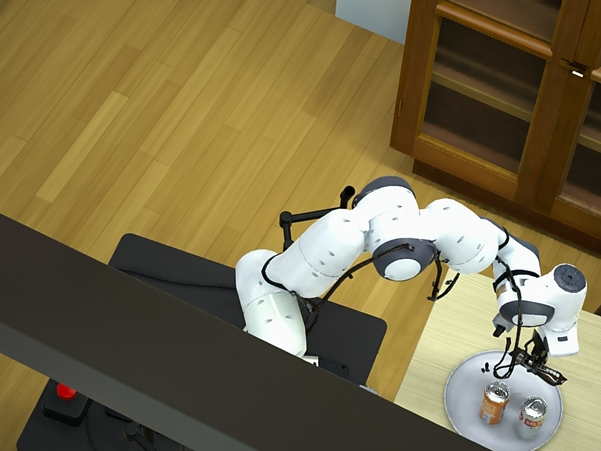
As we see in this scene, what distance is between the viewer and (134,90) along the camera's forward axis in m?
5.40

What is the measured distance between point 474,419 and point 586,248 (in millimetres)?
1269

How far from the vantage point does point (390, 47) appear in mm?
5543

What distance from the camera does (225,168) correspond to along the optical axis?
525.6 cm

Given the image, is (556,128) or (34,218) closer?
(556,128)

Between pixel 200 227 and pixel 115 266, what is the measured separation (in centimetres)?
104.3

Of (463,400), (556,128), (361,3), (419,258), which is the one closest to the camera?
(419,258)

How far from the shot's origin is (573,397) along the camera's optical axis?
13.353ft

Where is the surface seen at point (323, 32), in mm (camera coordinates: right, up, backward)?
(69, 591, -5564)

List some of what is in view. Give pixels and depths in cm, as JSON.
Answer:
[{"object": "dark wrapped snack bar", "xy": [548, 374], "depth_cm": 393.3}, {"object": "orange soda can", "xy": [495, 393], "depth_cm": 394.1}, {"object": "silver soda can", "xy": [527, 425], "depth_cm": 394.3}]

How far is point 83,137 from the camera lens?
529.3 centimetres

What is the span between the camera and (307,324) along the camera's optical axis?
4052mm

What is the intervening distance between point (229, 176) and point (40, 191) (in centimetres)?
54.0

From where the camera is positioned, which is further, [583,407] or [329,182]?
[329,182]

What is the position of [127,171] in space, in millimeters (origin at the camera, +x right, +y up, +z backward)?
(-498, 157, -5233)

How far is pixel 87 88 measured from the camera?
5395 mm

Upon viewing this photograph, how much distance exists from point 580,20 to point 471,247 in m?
1.12

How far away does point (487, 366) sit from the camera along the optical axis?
3747 mm
